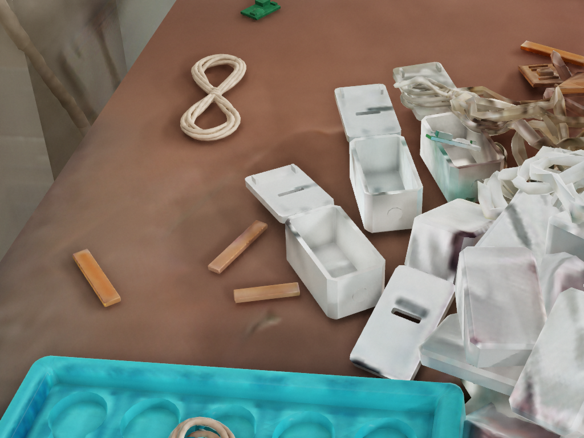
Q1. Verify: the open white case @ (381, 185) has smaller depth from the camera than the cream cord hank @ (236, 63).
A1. Yep

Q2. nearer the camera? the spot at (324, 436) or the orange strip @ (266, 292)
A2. I'd say the spot at (324, 436).

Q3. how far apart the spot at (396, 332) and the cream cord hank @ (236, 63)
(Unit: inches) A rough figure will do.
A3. I'd say 5 inches.

